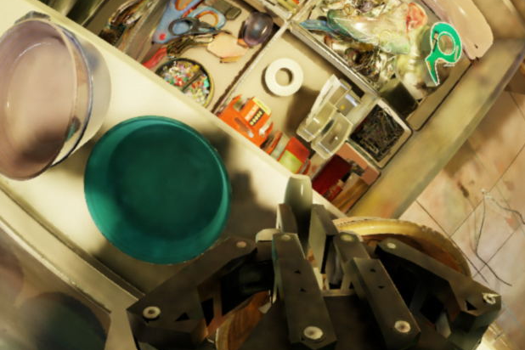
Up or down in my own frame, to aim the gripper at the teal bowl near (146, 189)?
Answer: down
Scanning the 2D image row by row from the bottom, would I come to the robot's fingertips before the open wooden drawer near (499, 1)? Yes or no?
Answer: yes
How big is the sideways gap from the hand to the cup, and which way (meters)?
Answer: left: 0.132
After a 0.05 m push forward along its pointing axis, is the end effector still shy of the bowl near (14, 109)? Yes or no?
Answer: yes
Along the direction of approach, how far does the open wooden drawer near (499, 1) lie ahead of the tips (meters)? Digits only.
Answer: 0.161
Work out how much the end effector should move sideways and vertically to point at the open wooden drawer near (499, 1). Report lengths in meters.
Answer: right: 0.280; up: 0.213
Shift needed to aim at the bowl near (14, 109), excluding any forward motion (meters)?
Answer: left: 0.223; up: 0.073
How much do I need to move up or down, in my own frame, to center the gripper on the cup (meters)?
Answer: up: 0.072
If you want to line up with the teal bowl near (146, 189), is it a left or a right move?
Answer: left
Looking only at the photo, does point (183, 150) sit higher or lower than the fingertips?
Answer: higher
